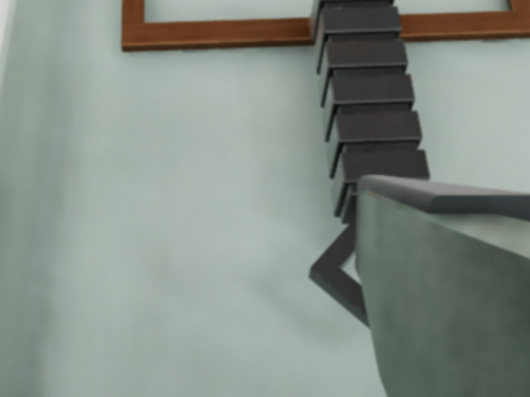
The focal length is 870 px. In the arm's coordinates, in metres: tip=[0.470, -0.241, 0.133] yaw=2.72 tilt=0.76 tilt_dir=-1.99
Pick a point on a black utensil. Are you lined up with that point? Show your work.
Black utensil: pixel (359, 118)
Where the gripper would land if it went straight down: (188, 378)
Error right in the picture ≈ 0.028 m
Error up in the picture ≈ 0.035 m
Picture right, in the arm's axes = (cos(yaw), sin(yaw)) = (cos(2.72), sin(2.72)) = (-0.912, 0.409)
Picture up, in the arm's axes = (-sin(yaw), cos(yaw)) = (-0.409, -0.912)
Move = error right · picture right + error up · picture up = 0.028 · (-0.912, 0.409) + 0.035 · (-0.409, -0.912) = (-0.040, -0.020) m
Goal = tip + move = (0.470, -0.241) + (-0.040, -0.020) = (0.430, -0.261) m
Distance to move = √((-0.040)² + (-0.020)²) = 0.045 m
Lined up (within 0.02 m)? 0.045 ≥ 0.02, so no
